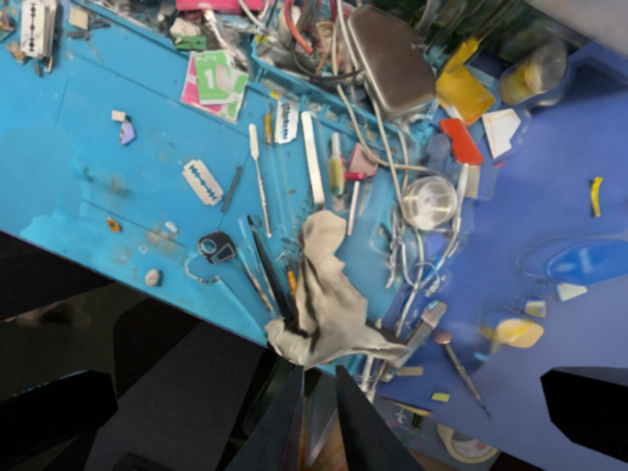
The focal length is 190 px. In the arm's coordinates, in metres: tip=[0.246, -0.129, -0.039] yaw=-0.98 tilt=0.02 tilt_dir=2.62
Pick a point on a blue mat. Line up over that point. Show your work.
Blue mat: at (60, 118)
Where the gripper would land: (319, 326)
Gap right in the image ≈ -0.235 m
Gap up in the image ≈ 0.171 m
Image right, in the arm's axes = (cos(yaw), sin(yaw)) = (cos(-0.98), sin(-0.98)) = (0.557, -0.830)
Image up, in the arm's axes = (-sin(yaw), cos(yaw)) = (0.830, 0.557)
Move = gap right × image right + gap up × image up = -0.235 × (0.557, -0.830) + 0.171 × (0.830, 0.557) = (0.011, 0.290) m
New position = tip + move = (0.246, -0.129) + (0.011, 0.290) = (0.257, 0.161) m
Length of the move = √(0.011² + 0.290²) = 0.290 m
Lined up to begin with (within 0.02 m)? 0.290 ≥ 0.02, so no
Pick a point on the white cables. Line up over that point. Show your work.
White cables: at (420, 250)
Where the gripper would land: (319, 326)
Gap right in the image ≈ 0.094 m
Gap up in the image ≈ 0.052 m
Image right, in the arm's axes = (cos(yaw), sin(yaw)) = (cos(-0.98), sin(-0.98)) = (0.557, -0.830)
Image up, in the arm's axes = (-sin(yaw), cos(yaw)) = (0.830, 0.557)
Move = gap right × image right + gap up × image up = 0.094 × (0.557, -0.830) + 0.052 × (0.830, 0.557) = (0.096, -0.049) m
New position = tip + move = (0.246, -0.129) + (0.096, -0.049) = (0.342, -0.178) m
Length of the move = √(0.096² + (-0.049)²) = 0.108 m
Lined up to begin with (within 0.02 m)? 0.108 ≥ 0.02, so no
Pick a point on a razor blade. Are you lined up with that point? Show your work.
Razor blade: at (26, 38)
Where the gripper would land: (319, 326)
Gap right in the image ≈ -0.242 m
Gap up in the image ≈ 0.228 m
Image right, in the arm's axes = (cos(yaw), sin(yaw)) = (cos(-0.98), sin(-0.98)) = (0.557, -0.830)
Image up, in the arm's axes = (-sin(yaw), cos(yaw)) = (0.830, 0.557)
Move = gap right × image right + gap up × image up = -0.242 × (0.557, -0.830) + 0.228 × (0.830, 0.557) = (0.054, 0.328) m
New position = tip + move = (0.246, -0.129) + (0.054, 0.328) = (0.300, 0.199) m
Length of the move = √(0.054² + 0.328²) = 0.332 m
Lined up (within 0.02 m)? 0.332 ≥ 0.02, so no
